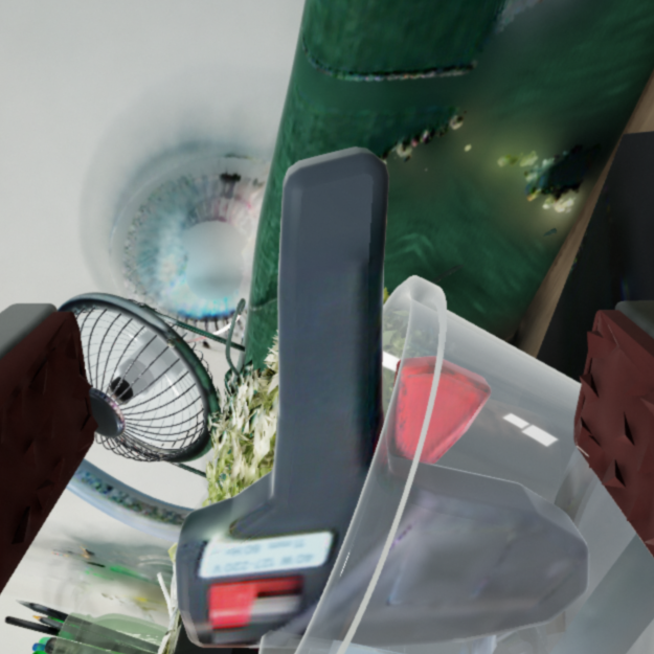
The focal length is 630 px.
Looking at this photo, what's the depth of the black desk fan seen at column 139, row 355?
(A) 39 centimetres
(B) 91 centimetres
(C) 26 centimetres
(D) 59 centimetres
(A) 39 centimetres

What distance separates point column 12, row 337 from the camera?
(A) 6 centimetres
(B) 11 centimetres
(A) 6 centimetres

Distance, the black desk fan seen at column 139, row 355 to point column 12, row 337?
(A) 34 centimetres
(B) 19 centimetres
(A) 34 centimetres

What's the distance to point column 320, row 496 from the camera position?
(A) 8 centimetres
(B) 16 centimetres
(B) 16 centimetres

